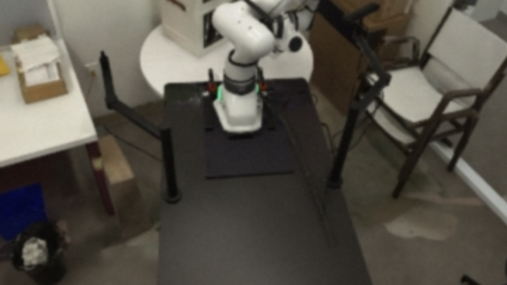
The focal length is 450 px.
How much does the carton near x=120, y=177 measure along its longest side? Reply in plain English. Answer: I'd guess 1.8 feet.
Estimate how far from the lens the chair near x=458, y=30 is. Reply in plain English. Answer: I'd estimate 8.2 feet.
